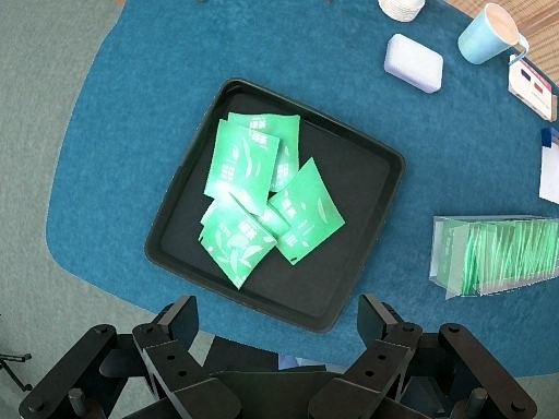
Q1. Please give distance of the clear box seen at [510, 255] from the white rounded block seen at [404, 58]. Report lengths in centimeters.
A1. 31.6

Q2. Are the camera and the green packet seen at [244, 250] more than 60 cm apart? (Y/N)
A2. N

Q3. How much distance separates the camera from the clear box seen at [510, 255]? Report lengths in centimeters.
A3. 28.4

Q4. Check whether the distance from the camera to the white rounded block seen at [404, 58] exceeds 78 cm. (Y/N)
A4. N

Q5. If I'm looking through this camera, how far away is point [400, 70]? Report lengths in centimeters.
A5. 34.7

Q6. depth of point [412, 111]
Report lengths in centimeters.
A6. 37.9

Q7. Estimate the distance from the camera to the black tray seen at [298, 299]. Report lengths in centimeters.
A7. 39.3

